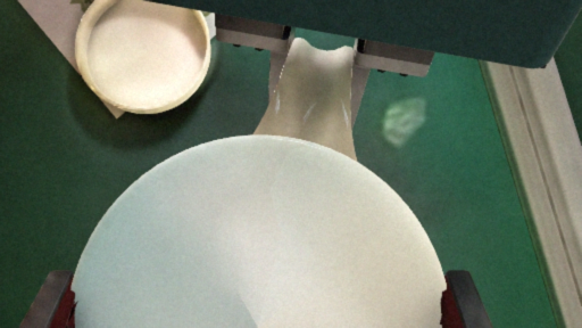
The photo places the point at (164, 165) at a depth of 14.8 cm.
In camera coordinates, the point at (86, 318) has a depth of 14.3 cm.
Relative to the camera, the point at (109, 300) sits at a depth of 14.3 cm.
